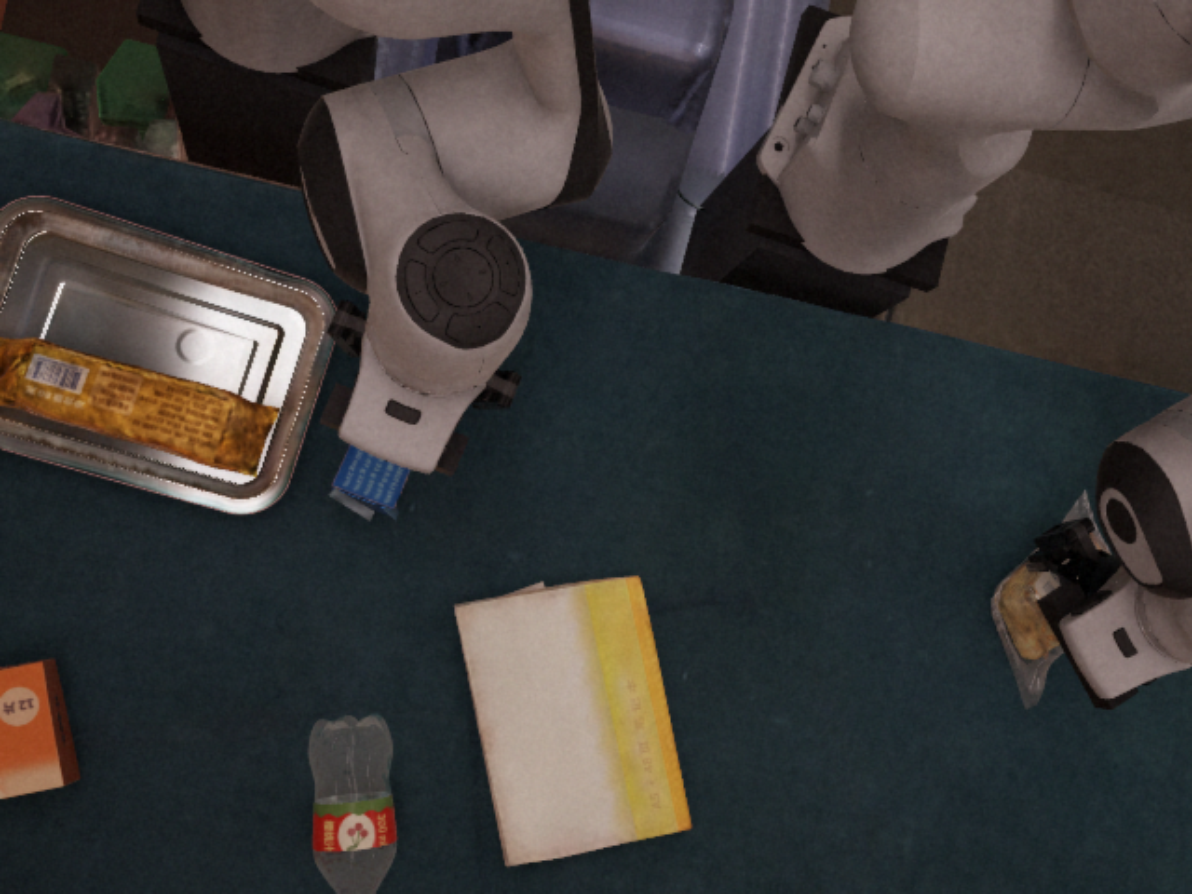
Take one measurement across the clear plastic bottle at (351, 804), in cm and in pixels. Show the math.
Physical size ~ 5.6 cm
Endpoints: (313, 806), (392, 802)
Size in pixels = sqrt((392 - 313)**2 + (806 - 802)**2) = 79 px
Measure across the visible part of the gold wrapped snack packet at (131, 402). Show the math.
Physical size ~ 5.4 cm
Endpoints: (121, 440), (142, 367)
Size in pixels = sqrt((142 - 121)**2 + (440 - 367)**2) = 76 px
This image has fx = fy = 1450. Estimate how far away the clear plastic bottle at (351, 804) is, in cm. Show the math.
Distance from the camera = focal length * physical size / size in pixels = 1450 * 5.6 / 79 = 102.8 cm
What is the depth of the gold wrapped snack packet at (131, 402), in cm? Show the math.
Distance from the camera = focal length * physical size / size in pixels = 1450 * 5.4 / 76 = 103.0 cm
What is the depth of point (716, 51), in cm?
121.5
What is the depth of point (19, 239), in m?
1.06
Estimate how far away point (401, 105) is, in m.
0.80
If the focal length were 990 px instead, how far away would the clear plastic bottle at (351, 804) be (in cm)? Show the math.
Distance from the camera = focal length * physical size / size in pixels = 990 * 5.6 / 79 = 70.2 cm
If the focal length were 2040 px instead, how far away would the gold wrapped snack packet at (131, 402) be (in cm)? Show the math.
Distance from the camera = focal length * physical size / size in pixels = 2040 * 5.4 / 76 = 144.9 cm
